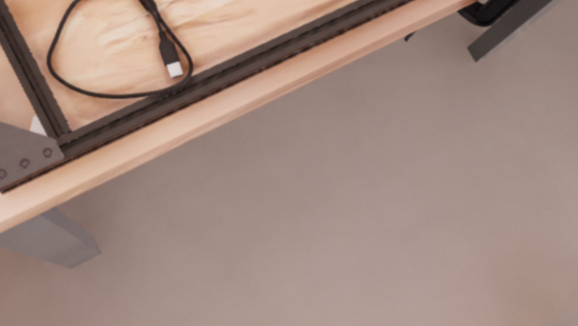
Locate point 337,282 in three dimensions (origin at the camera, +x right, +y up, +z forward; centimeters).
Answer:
(11.0, -26.9, 143.1)

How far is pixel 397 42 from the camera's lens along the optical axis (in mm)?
1583

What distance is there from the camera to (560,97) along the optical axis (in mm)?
1627

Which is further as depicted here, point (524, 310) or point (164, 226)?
point (524, 310)

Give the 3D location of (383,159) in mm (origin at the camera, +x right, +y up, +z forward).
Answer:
(224, 7, 1511)

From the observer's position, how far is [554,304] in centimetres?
150.5

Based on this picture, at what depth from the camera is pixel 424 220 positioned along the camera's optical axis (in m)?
1.50

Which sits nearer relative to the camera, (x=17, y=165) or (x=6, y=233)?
(x=17, y=165)

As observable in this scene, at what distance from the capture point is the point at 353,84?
1539mm

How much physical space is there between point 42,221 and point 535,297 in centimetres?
116.4

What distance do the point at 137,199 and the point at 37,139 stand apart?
874 millimetres

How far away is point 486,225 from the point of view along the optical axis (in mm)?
1520

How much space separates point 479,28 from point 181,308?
3.312 ft

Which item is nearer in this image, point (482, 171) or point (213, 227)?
point (213, 227)

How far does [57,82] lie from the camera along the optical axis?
1.882 feet

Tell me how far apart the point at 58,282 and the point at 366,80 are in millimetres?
840

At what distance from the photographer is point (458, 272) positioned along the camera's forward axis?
1483mm
